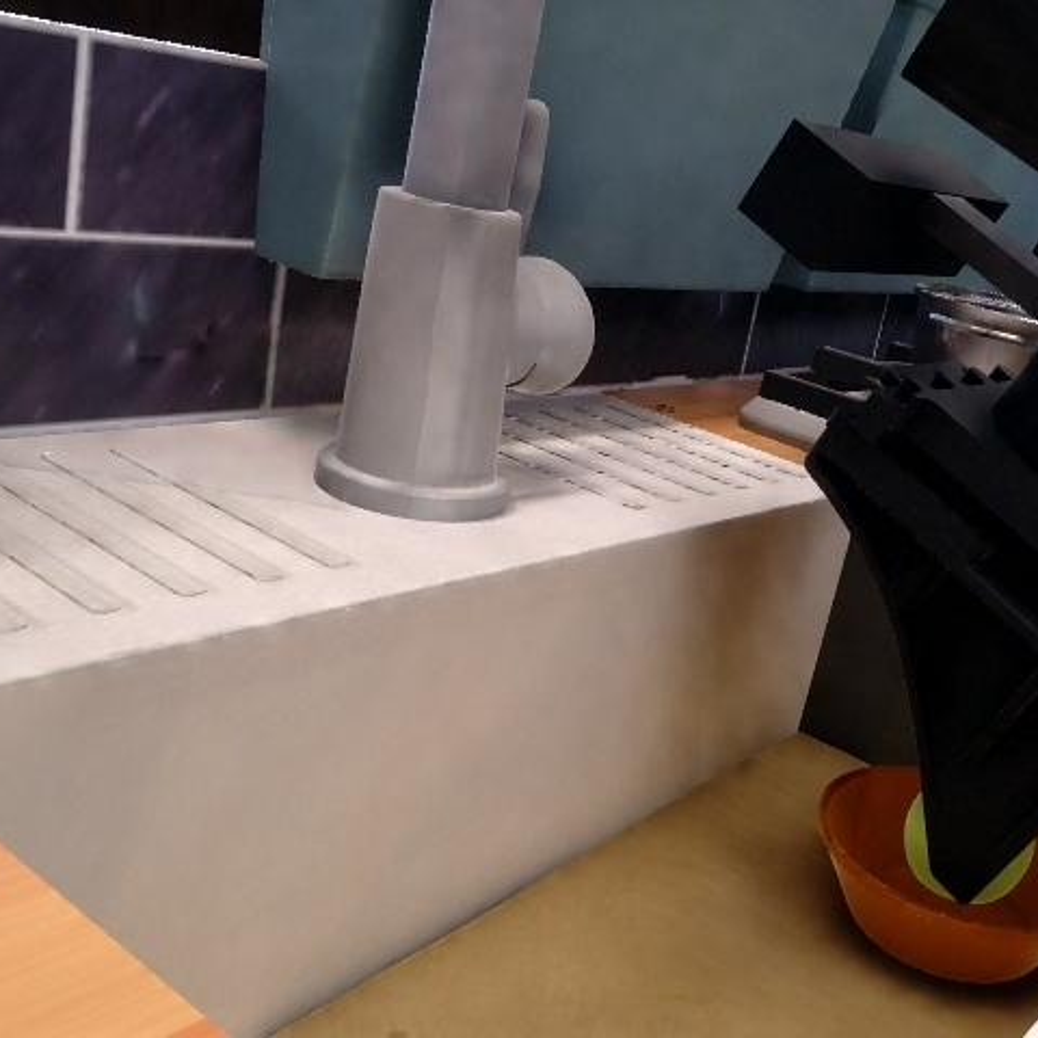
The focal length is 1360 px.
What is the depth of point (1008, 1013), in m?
0.347
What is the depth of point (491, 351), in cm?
33.1
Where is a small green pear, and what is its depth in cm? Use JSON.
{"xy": [917, 829], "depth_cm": 35.6}
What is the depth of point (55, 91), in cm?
31.0
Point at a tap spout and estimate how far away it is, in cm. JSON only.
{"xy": [478, 61], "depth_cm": 31.1}
